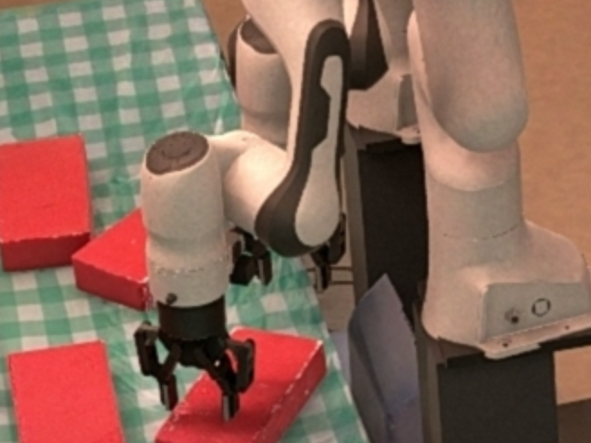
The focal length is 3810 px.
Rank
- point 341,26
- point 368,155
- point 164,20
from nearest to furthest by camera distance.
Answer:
point 341,26 → point 368,155 → point 164,20

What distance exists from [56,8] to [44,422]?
1.056 meters

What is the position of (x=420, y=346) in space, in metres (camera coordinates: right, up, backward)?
(0.149, -0.149, -4.530)

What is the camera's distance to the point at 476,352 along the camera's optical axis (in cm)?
440.5

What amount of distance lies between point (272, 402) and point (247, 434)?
67 millimetres

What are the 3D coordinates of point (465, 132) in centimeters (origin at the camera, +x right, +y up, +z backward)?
(18.8, 9.8, -420.3)

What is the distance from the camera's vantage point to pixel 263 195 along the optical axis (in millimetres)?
4078

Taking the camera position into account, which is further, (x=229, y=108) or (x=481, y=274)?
(x=229, y=108)

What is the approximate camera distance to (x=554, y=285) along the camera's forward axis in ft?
14.463

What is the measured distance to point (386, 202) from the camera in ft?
16.041

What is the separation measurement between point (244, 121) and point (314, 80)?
315 millimetres

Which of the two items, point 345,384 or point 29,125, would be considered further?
point 29,125

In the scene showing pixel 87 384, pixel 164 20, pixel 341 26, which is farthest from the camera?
pixel 164 20

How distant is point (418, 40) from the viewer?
431.2 cm

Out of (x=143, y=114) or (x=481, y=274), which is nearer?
(x=481, y=274)

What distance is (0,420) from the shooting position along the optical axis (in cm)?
438.5

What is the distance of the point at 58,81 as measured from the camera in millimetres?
5044

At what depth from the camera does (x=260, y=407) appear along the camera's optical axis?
428.9 centimetres

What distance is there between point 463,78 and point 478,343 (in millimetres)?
369

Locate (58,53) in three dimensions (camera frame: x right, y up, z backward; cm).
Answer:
(-31.7, 22.5, -511.1)

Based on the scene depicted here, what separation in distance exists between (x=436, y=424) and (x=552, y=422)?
13.6cm

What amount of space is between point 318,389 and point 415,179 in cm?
56.5

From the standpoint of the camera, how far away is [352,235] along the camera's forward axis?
5.033 metres
